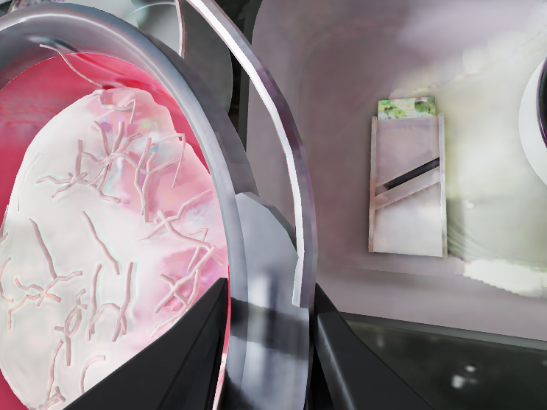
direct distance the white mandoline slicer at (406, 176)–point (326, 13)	23.6 cm.
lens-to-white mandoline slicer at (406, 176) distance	38.6 cm.
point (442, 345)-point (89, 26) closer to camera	Point (89, 26).
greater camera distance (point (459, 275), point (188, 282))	Point (459, 275).
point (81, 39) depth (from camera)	12.8 cm.
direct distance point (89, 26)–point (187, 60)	13.4 cm.
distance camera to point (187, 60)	23.9 cm.
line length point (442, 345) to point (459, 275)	15.7 cm.
